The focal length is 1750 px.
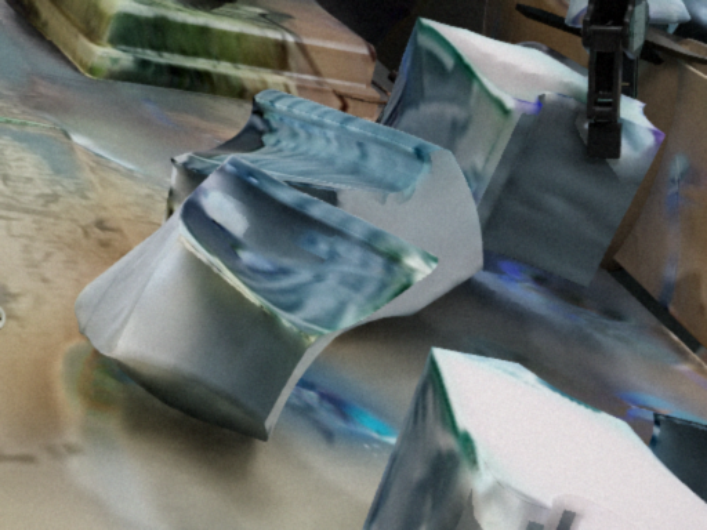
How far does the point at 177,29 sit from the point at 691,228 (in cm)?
38.9

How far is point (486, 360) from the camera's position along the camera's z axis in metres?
0.664

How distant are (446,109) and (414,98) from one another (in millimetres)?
31

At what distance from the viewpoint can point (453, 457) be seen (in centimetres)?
61.9

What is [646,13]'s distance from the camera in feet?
3.332

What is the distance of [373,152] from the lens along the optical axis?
90.2 centimetres

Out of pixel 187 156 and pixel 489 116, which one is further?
pixel 489 116

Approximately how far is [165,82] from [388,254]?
1.715 feet

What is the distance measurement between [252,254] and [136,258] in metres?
0.057

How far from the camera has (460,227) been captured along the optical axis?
0.921 meters

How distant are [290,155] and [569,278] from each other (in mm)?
194

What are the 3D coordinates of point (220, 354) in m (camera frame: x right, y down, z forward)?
(-0.055, 0.037, 0.720)

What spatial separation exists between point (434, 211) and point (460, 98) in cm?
9.7

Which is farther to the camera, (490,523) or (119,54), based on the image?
(119,54)

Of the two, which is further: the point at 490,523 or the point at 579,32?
the point at 579,32

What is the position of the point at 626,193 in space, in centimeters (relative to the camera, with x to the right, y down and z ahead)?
(15.3, -4.0, 98.6)

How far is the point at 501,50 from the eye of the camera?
1.024 meters

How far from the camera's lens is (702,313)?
1073 mm

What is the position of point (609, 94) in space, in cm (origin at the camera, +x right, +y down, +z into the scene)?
(14.0, -9.3, 95.8)

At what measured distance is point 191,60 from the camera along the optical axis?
4.087 ft

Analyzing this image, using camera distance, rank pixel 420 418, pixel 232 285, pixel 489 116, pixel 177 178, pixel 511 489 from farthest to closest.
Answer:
pixel 489 116, pixel 177 178, pixel 232 285, pixel 420 418, pixel 511 489

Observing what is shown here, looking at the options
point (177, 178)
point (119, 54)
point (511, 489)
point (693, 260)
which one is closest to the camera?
point (511, 489)

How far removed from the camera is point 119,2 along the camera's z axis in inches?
47.50
